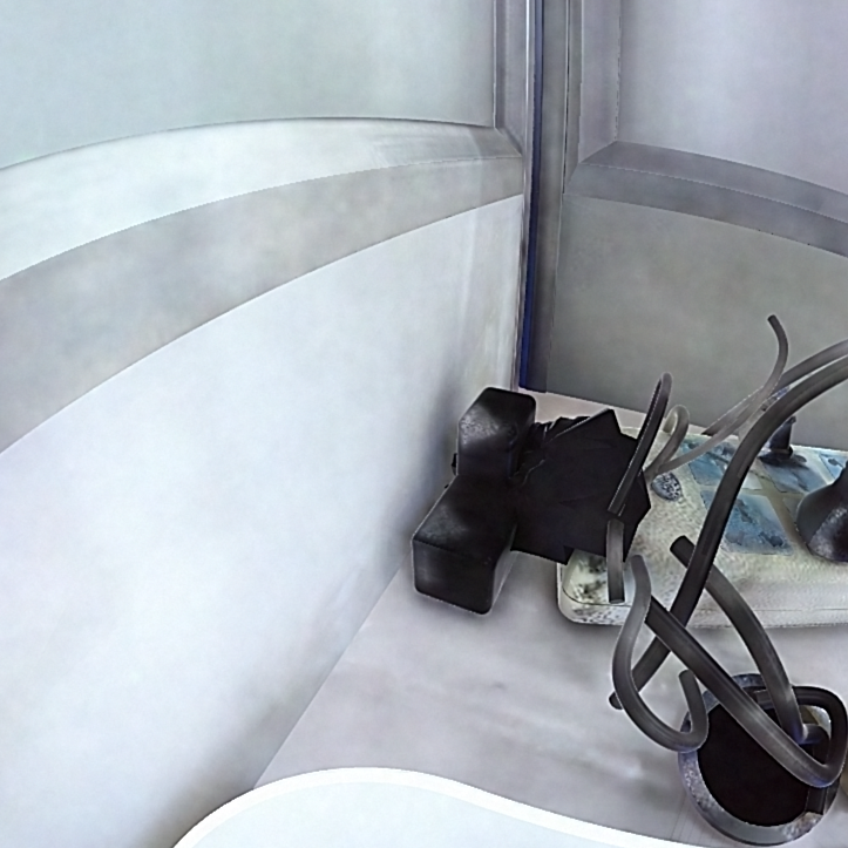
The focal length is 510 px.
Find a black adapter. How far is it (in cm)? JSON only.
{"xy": [487, 521], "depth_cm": 17.9}
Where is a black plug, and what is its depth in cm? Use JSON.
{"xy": [838, 515], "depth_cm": 14.7}
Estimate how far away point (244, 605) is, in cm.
11.0
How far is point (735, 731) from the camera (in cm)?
13.7
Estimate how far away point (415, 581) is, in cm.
18.5
